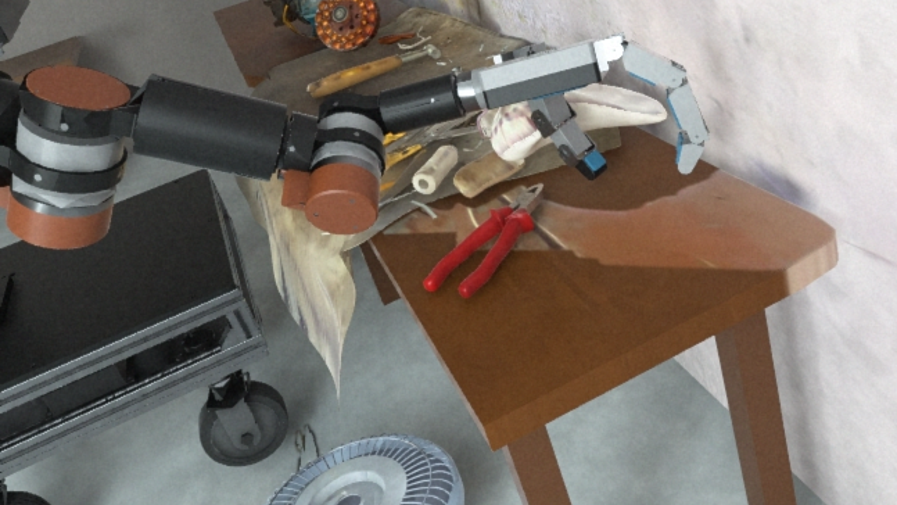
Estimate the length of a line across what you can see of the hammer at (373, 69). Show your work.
Real size ≈ 23.1 cm
Edge pixels: (307, 91), (437, 48)
Size in pixels = √((437 - 307)² + (91 - 48)²) = 137 px
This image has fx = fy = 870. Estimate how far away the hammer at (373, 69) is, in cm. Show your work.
Depth = focal length × real size / size in pixels = 870 × 23.1 / 137 = 146.7 cm
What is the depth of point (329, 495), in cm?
115.0
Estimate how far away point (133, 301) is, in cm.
127.7
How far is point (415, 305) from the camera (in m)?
0.853
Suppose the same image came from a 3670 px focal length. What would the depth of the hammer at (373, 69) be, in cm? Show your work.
Depth = focal length × real size / size in pixels = 3670 × 23.1 / 137 = 618.8 cm
